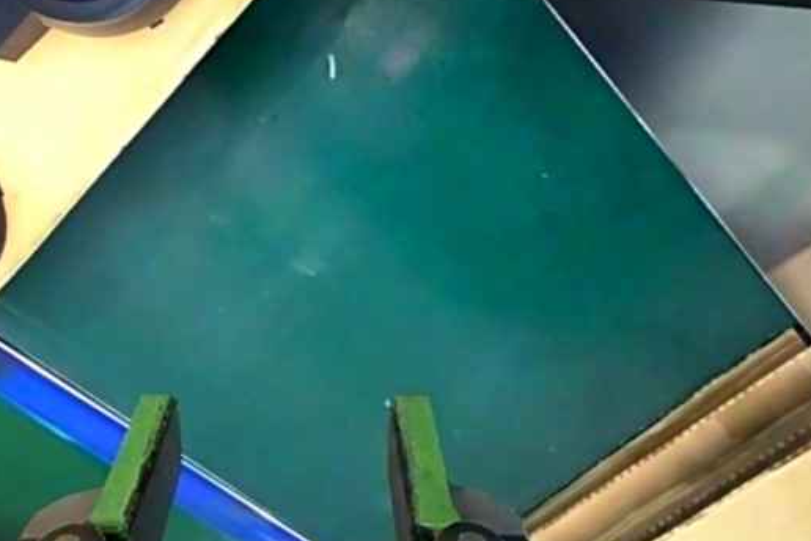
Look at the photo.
viewer distance to the spot at pixel (590, 533): 50 cm
fingertip line-up move for the spot at pixel (590, 533): 23 cm right, 30 cm down
